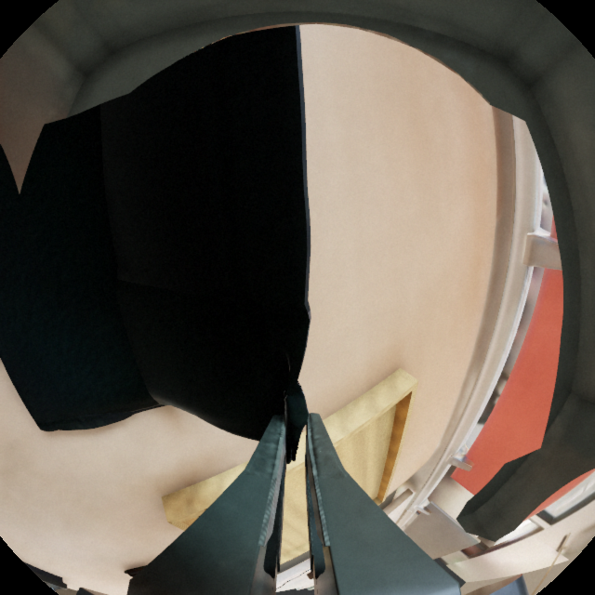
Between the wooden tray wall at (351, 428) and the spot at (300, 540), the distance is 14 inches.
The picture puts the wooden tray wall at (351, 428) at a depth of 8 inches.
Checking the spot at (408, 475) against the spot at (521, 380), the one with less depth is the spot at (521, 380).
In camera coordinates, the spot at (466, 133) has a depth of 7 inches.
